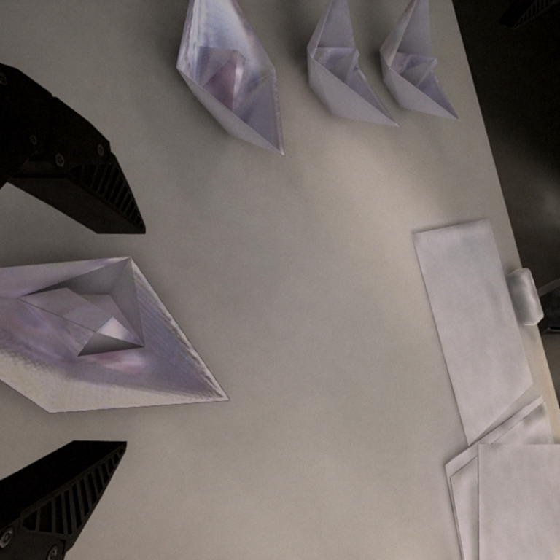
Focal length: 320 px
Question: Camera distance of the single white paper sheet at column 459, row 278?
Answer: about 47.0 cm

Question: how far away is point column 63, row 537 from the camera in this shot
Answer: about 11.5 cm

Question: Which of the small white block at column 523, row 283 and the pale lavender paper boat at column 79, row 345 is at the front, depth-wise?
Answer: the pale lavender paper boat

Question: If I'm looking through this camera, how far away is point column 460, row 553?
Answer: about 39.3 cm

Question: Point column 101, row 321: less than 30 cm from camera?
Answer: yes

